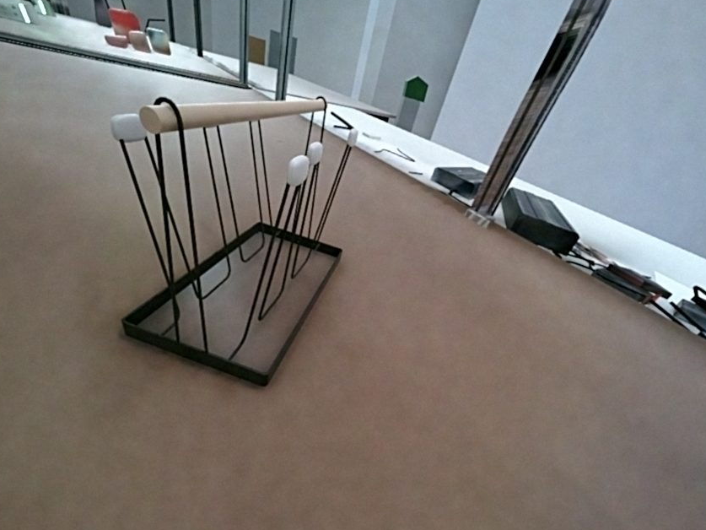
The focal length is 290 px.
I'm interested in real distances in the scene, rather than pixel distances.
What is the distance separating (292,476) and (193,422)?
77mm

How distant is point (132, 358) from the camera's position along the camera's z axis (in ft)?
0.743

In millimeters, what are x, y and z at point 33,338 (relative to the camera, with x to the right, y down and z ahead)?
(-243, 57, 221)

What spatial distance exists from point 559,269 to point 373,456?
54.4cm

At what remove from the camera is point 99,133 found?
60.6cm

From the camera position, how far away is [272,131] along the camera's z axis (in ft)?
3.244

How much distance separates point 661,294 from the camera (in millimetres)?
531

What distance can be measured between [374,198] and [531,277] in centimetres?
35.3

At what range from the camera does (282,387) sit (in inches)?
9.25

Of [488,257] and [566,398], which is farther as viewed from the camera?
[488,257]

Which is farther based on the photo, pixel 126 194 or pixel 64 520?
pixel 126 194

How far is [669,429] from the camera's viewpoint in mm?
295

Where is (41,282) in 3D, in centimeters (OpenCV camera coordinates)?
(-28.2, 1.7, 26.7)

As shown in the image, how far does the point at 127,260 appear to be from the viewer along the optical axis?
317 mm

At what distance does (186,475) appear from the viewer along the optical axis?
0.565 ft

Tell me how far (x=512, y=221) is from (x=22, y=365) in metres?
0.790

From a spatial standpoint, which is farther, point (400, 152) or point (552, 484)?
point (400, 152)
